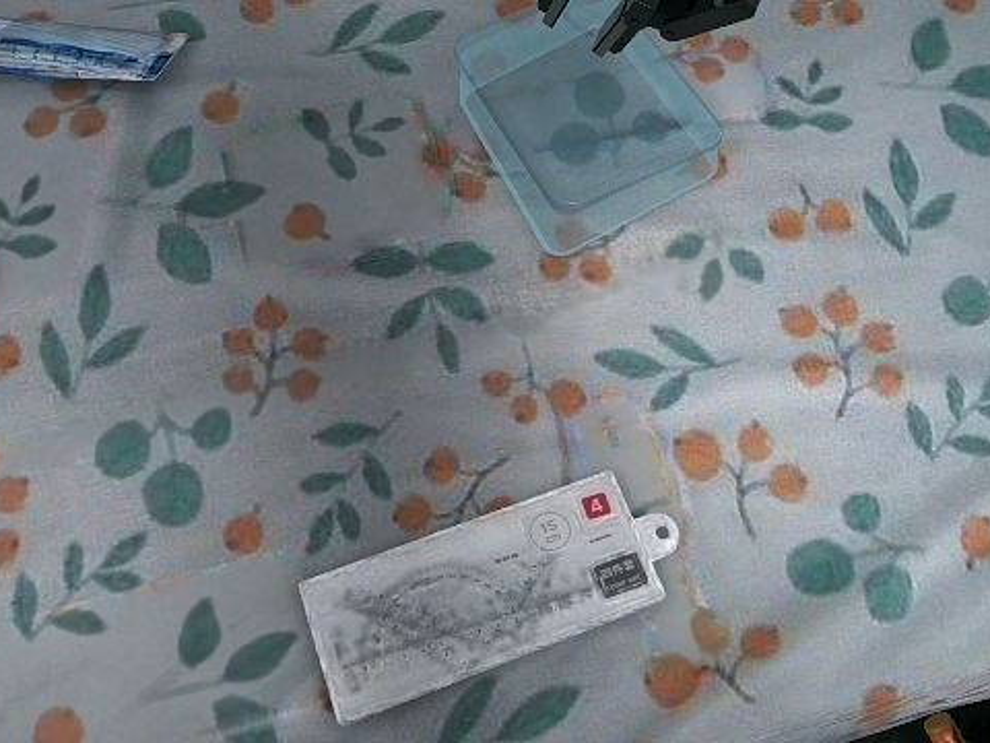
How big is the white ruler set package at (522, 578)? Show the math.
Physical span ≈ 19.7 cm
Edge pixels: (317, 655), (674, 522)
Span in the image = √((674 - 317)² + (655 - 522)²) = 381 px
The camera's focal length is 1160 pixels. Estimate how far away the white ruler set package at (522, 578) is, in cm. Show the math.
Depth = focal length · physical span / span in the image = 1160 · 19.7 / 381 = 60.0 cm
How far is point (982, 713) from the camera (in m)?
1.108
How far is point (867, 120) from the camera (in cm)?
73.8
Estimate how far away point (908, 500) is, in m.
0.640
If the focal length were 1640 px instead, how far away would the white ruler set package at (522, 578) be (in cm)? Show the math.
Depth = focal length · physical span / span in the image = 1640 · 19.7 / 381 = 84.8 cm
